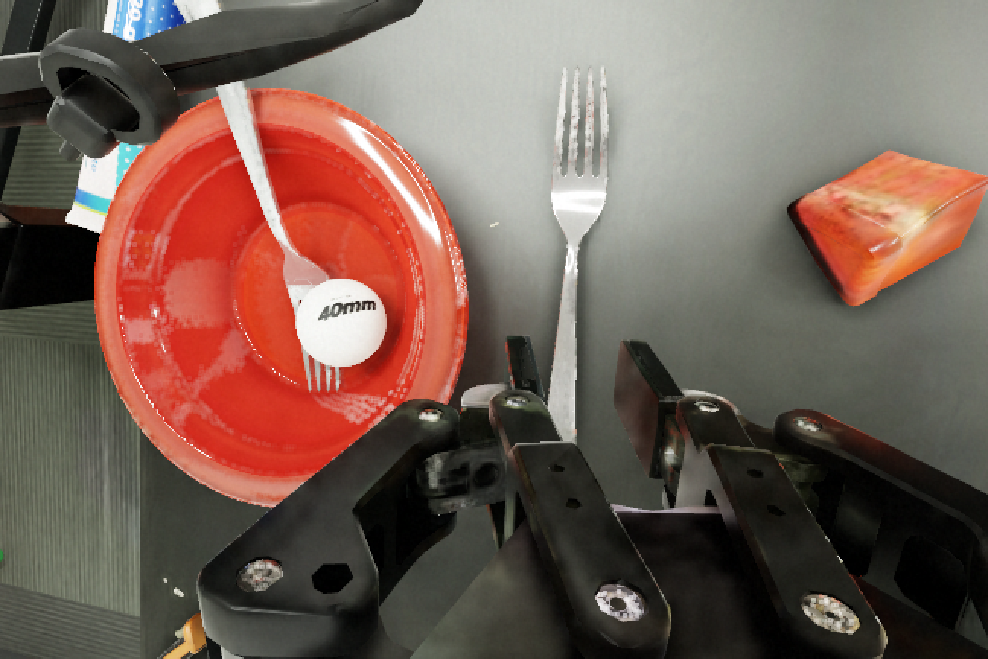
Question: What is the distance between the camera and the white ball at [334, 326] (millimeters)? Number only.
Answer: 245

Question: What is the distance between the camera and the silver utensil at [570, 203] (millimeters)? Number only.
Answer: 262

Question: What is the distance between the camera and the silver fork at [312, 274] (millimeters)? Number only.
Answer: 276

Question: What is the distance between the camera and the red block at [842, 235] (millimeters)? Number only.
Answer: 208

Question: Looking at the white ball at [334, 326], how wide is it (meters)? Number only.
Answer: 0.039

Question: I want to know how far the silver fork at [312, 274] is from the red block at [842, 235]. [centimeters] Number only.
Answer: 21.8

